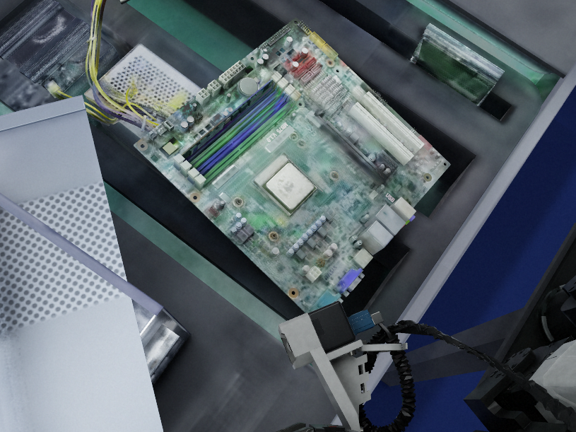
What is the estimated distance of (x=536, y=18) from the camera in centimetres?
68.5

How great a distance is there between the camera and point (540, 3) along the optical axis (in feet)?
2.274

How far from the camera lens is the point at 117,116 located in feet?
1.863

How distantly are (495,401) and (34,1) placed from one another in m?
0.648

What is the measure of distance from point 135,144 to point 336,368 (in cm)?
30.2

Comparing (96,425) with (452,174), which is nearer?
(96,425)

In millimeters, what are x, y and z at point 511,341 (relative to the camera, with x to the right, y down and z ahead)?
(215, 121, 543)

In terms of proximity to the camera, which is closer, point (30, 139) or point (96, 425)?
point (96, 425)

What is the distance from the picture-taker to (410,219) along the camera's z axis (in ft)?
1.864

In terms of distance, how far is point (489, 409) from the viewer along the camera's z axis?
36.4cm

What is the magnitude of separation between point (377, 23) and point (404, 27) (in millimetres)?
37

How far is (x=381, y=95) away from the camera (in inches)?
26.19

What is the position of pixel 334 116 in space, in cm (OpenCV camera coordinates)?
(5.1, -10.9, 62.0)

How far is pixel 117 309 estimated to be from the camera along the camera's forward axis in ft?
1.306

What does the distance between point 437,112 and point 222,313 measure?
1.083ft

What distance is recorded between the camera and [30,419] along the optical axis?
37.4 centimetres

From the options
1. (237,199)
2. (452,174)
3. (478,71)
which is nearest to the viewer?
(237,199)
